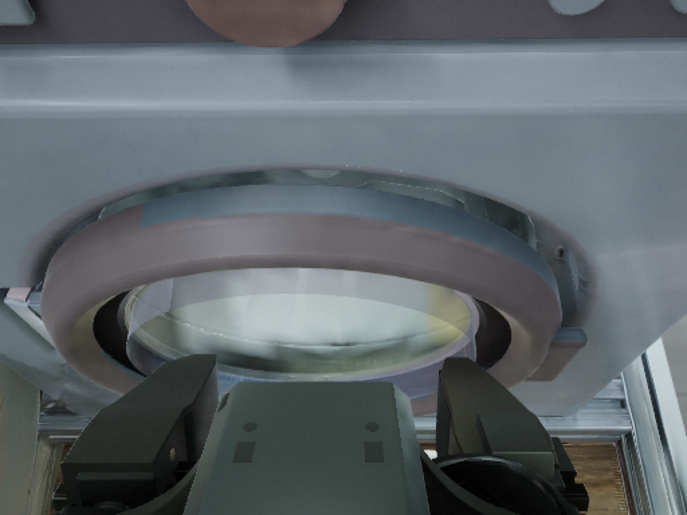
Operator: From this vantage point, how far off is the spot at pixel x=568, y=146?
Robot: 21 centimeters
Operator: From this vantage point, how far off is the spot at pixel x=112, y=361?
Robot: 34 centimeters
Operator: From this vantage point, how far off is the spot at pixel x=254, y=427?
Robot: 9 centimeters
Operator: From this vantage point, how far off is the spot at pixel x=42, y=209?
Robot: 24 centimeters
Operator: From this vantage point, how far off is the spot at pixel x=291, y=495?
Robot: 7 centimeters
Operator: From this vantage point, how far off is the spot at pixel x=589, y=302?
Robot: 31 centimeters
